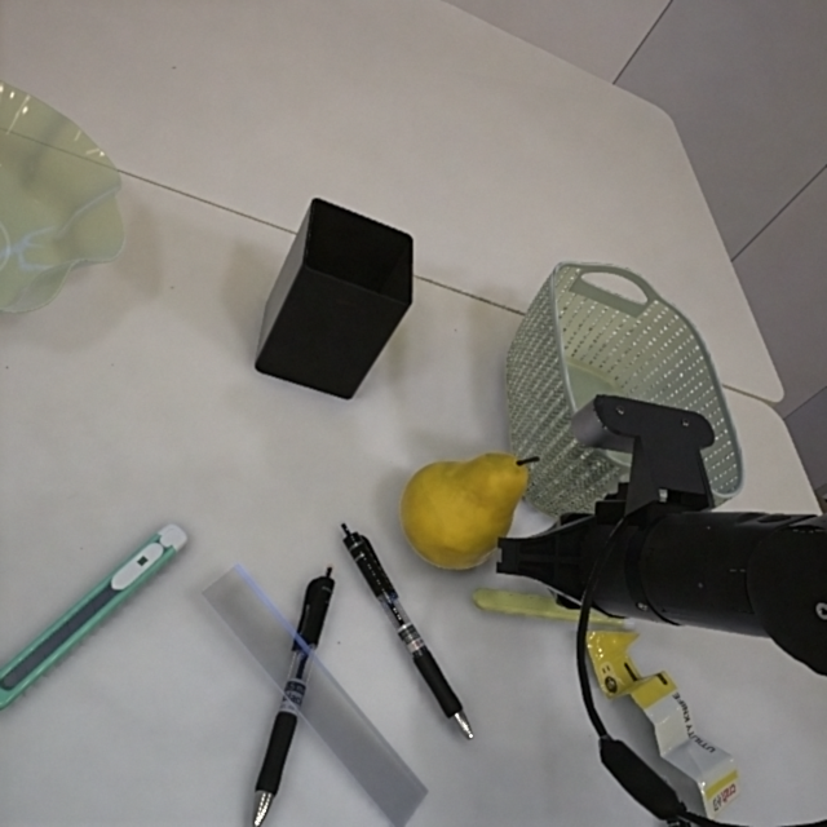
depth of the clear ruler located at column 262, row 644
Write numbers in words.
Forty-one centimetres
Give the 3D distance separating the folded packaging located at column 614, row 681 and the black pen located at column 429, row 669. Write numbers in words.
Fourteen centimetres
Tell me if the yellow pear located at column 449, row 512 is wider than 9 centimetres.
No
